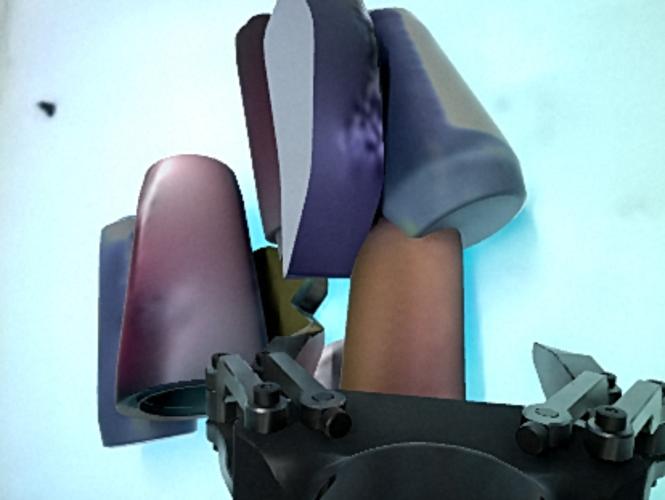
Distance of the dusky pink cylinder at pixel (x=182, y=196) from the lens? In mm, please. 237 mm
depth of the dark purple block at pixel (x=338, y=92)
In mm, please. 202 mm
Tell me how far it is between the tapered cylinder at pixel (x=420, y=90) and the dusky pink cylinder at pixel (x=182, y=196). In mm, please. 107 mm
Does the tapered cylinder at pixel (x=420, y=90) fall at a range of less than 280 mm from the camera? yes
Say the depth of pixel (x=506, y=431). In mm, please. 129 mm
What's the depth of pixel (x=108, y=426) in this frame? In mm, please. 242 mm
